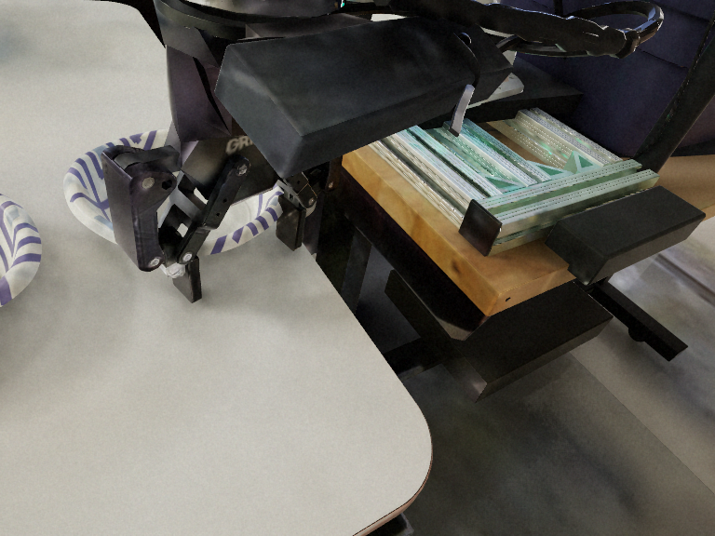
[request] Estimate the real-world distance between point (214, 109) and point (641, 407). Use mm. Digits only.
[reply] 1435
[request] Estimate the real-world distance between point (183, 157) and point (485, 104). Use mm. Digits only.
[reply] 419
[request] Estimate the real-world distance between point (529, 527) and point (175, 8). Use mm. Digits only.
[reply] 1118
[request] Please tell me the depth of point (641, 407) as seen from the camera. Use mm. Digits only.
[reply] 1262
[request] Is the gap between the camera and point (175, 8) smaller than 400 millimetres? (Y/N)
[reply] Y
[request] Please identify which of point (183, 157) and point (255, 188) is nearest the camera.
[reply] point (183, 157)
